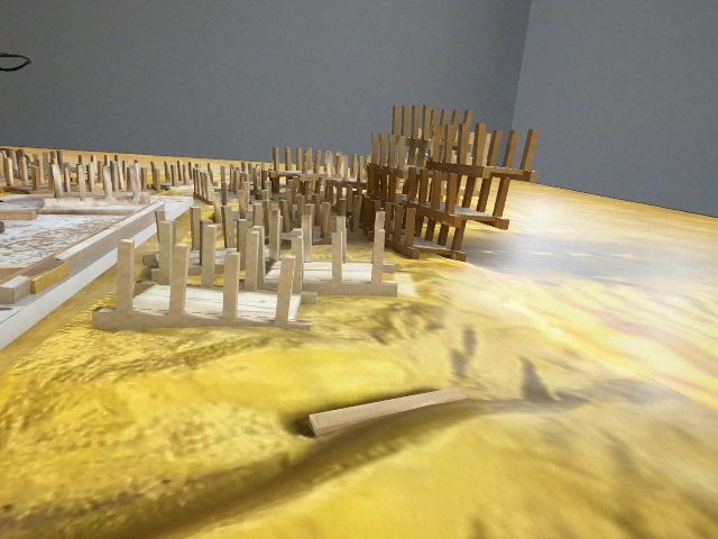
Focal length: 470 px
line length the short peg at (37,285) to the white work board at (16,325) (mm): 52
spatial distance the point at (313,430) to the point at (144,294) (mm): 220
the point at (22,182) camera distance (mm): 1060
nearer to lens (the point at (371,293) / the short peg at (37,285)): short peg at (37,285)
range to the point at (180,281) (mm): 351
